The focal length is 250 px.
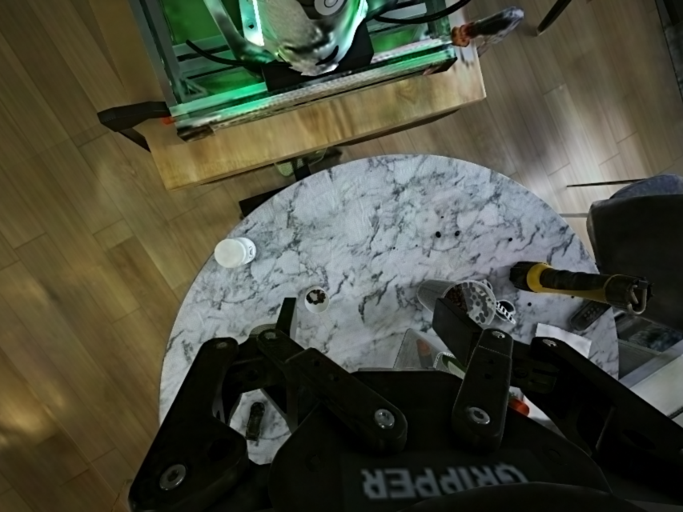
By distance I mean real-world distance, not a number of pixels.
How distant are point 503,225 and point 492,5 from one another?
144.3 centimetres

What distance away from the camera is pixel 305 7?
27.5 centimetres

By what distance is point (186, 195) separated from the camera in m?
1.11

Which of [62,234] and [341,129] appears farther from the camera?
[62,234]

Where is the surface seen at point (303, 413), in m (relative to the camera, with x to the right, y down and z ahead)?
(-0.015, 0.057, 0.090)

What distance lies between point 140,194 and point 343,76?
1.12 m

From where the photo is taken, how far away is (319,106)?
434 mm

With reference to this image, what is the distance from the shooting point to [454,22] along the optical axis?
46.2 cm

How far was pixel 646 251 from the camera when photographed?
2.709ft

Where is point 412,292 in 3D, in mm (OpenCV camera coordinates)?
(149, 78, 553)

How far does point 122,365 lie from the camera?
1107 mm

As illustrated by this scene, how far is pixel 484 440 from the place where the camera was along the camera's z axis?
6.5 cm

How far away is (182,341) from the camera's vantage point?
1.568 feet

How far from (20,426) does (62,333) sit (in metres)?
0.47

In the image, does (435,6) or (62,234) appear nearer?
(435,6)

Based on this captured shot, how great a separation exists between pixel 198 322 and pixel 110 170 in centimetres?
105.6

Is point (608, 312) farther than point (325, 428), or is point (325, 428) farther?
point (608, 312)
